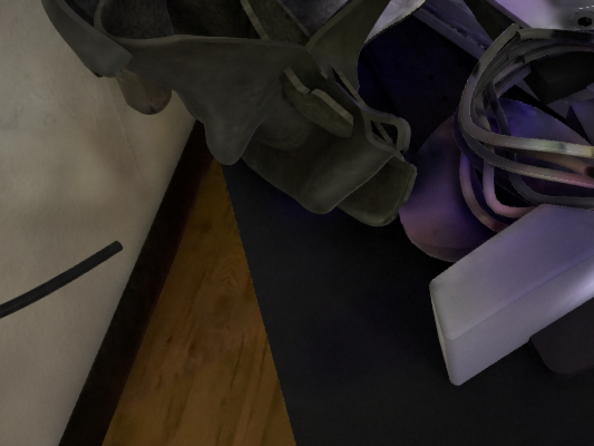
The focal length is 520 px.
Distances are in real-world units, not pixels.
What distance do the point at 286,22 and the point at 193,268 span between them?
100.8cm

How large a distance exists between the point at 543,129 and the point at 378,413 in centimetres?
19.8

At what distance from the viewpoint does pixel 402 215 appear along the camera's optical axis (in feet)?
1.019

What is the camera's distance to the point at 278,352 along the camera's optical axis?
0.352 metres

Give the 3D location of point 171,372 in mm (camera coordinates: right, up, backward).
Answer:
(-282, -336, -1176)

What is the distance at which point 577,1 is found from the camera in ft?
1.054

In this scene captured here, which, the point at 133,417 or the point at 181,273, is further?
the point at 181,273

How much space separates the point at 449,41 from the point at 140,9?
253mm

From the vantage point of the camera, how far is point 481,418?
11.79 inches

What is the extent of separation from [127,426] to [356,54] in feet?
3.434

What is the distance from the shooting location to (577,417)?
287mm

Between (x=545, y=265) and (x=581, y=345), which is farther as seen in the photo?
(x=581, y=345)

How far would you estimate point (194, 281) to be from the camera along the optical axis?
1.278 meters

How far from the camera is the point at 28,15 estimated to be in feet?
2.842

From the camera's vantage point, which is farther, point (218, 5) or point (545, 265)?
point (218, 5)

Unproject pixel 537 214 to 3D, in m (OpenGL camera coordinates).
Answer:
(0.120, 0.004, -0.257)

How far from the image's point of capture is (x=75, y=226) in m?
1.011
